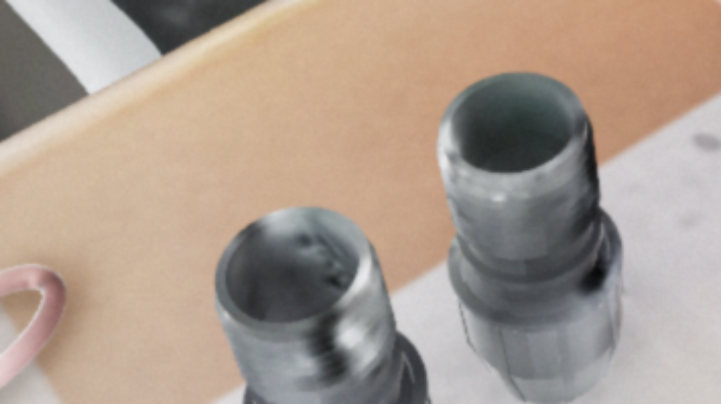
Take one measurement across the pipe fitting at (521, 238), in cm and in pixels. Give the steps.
Real size ≈ 4.4 cm
Endpoints: (451, 245), (617, 230)
Apparent size = √((617 - 451)² + (245 - 230)²) = 167 px
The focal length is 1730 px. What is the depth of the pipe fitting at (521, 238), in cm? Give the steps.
Depth = focal length × real size / apparent size = 1730 × 4.4 / 167 = 45.6 cm
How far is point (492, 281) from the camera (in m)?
0.438
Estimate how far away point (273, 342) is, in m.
0.386
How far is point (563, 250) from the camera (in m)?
0.434
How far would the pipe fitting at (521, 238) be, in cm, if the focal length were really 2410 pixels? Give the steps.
Depth = focal length × real size / apparent size = 2410 × 4.4 / 167 = 63.5 cm
